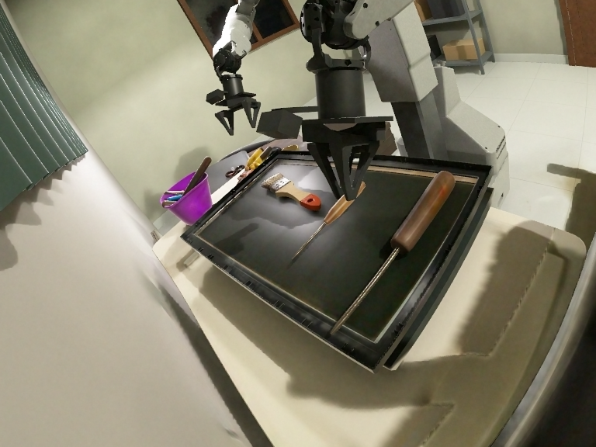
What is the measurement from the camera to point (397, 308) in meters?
0.254

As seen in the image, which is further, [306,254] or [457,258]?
[306,254]

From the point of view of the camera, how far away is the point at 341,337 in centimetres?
25.4

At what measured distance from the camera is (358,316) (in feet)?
0.876

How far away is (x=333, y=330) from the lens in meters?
0.252

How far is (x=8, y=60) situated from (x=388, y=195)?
0.931 meters

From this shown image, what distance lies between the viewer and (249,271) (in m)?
0.383

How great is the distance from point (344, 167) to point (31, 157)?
0.396 metres

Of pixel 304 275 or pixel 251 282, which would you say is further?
pixel 251 282

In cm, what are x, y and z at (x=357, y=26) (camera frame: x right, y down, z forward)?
(6.3, -20.9, 27.5)

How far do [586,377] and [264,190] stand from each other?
1.731 ft

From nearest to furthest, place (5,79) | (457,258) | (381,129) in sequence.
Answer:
(457,258) → (381,129) → (5,79)

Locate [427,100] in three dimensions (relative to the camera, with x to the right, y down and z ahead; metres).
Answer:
(0.445, -0.423, 0.935)

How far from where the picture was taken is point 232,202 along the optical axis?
1.903 ft

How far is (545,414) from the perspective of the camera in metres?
0.112

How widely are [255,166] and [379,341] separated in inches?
24.76

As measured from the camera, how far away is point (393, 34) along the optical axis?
0.760 meters
